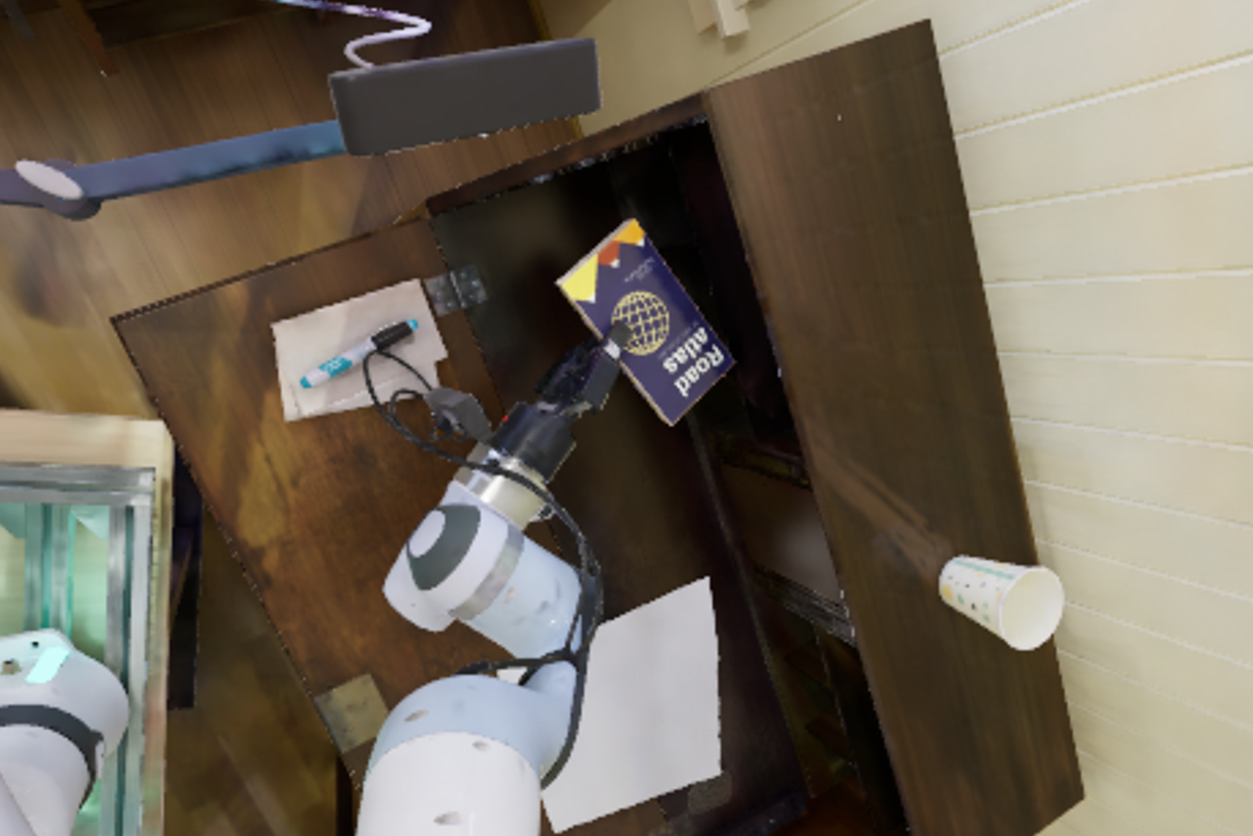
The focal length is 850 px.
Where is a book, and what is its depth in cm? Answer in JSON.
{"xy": [615, 288], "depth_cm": 86.3}
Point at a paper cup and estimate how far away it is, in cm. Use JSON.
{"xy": [986, 596], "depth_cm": 90.8}
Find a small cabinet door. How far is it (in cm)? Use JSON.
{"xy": [790, 520], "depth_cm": 101.3}
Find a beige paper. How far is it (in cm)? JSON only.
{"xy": [309, 348], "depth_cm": 90.8}
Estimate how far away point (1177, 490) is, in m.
0.861
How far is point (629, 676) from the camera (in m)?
1.133
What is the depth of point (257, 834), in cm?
176.8
